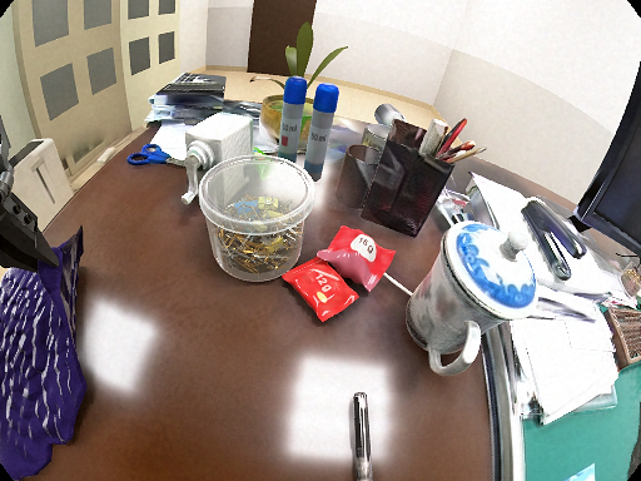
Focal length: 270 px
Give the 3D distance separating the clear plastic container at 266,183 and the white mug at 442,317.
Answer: approx. 173 millimetres
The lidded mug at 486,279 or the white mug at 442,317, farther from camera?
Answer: the white mug
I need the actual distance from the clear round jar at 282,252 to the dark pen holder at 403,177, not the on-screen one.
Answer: approx. 151 millimetres
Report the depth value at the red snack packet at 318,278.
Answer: approx. 236 millimetres
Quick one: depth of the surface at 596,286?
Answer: approx. 221 millimetres
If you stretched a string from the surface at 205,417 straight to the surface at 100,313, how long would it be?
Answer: approx. 136 millimetres
